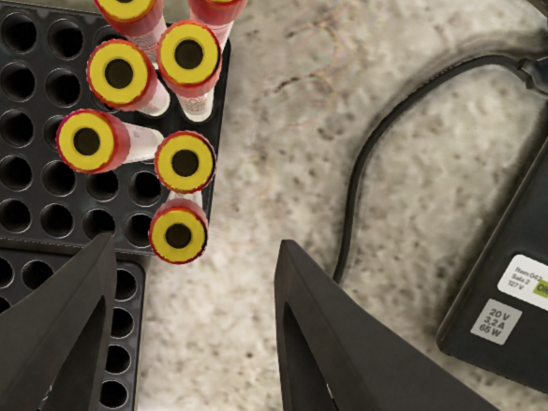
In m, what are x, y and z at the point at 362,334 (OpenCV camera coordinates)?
(0.013, 0.020, 0.072)

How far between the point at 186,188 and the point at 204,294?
0.13 meters

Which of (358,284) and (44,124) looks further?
(358,284)

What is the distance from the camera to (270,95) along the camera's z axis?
0.716 ft

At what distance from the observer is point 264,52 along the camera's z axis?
0.21 m

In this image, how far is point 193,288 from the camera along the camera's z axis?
22.6cm

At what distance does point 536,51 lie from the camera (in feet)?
0.77

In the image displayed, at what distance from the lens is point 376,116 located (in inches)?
8.95

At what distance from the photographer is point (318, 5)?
0.708 feet

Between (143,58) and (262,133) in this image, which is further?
(262,133)

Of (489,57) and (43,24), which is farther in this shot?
(489,57)

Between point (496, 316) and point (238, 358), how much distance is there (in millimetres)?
124

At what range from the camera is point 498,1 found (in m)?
0.23

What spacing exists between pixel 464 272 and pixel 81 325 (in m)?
0.21

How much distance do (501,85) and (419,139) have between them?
0.138 feet

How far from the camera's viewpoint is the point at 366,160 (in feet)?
0.75

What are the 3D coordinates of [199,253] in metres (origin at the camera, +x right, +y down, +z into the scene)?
(-0.019, 0.012, 0.114)
